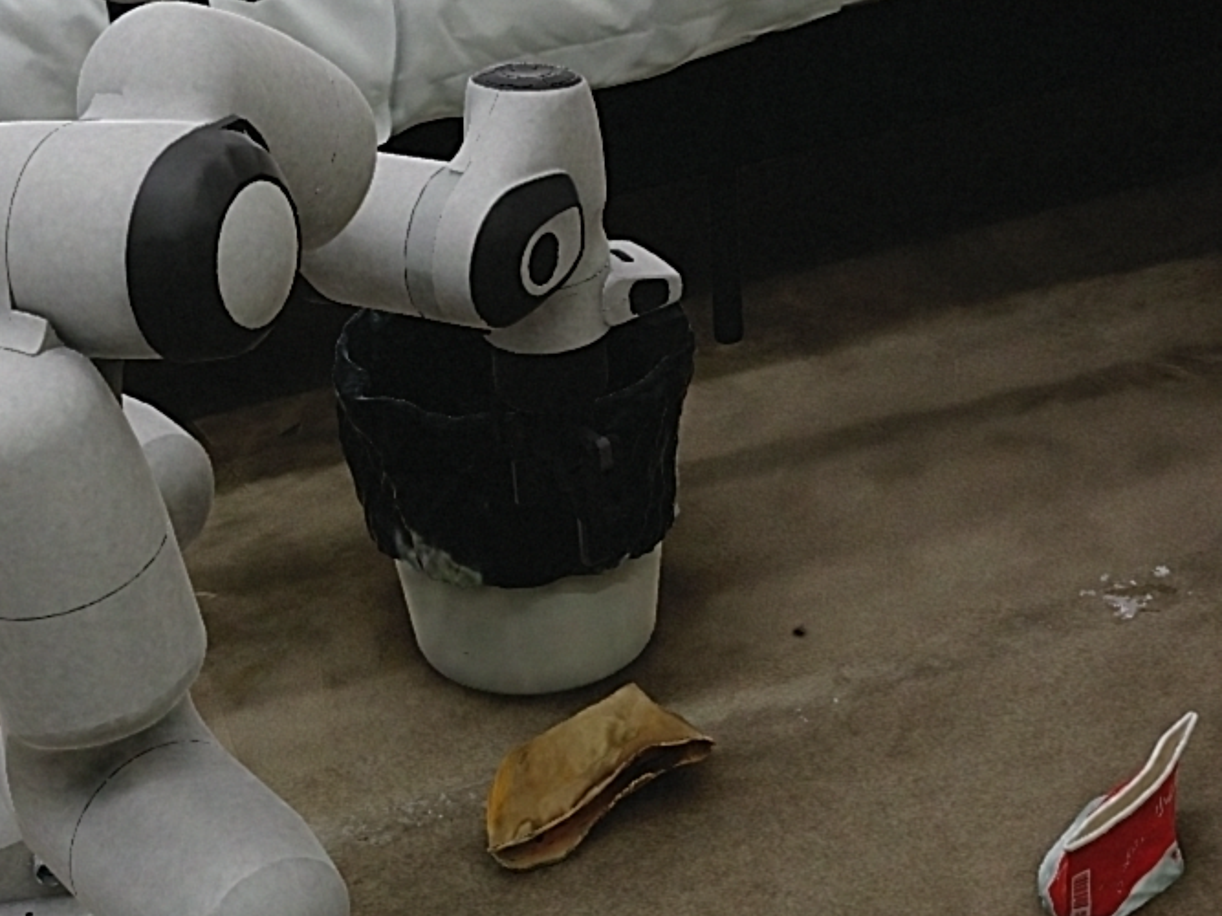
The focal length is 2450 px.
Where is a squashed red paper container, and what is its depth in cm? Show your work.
Position in the image: (1103, 850)
Edges: (1105, 795), (1179, 875)
Size in the image = sqrt((1179 - 1105)^2 + (875 - 795)^2) = 109 px
Actual size: about 7.3 cm
Depth = focal length * actual size / size in the image = 2450 * 7.3 / 109 = 164.1 cm
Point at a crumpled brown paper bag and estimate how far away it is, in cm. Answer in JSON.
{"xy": [609, 741], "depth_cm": 178.6}
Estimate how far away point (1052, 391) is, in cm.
221.2
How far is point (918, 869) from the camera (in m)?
1.71
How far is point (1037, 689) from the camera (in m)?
1.85
